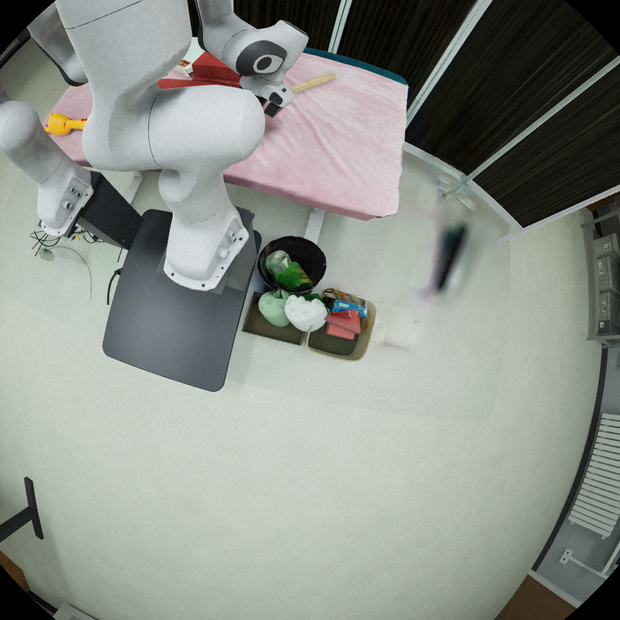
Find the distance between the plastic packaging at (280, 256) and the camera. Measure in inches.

42.5 inches

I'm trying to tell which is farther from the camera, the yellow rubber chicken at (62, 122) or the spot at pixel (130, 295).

the spot at pixel (130, 295)

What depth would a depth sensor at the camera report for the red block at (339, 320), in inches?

43.1 inches

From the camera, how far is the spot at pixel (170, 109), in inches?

8.6 inches

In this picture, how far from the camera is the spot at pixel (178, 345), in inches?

42.4 inches

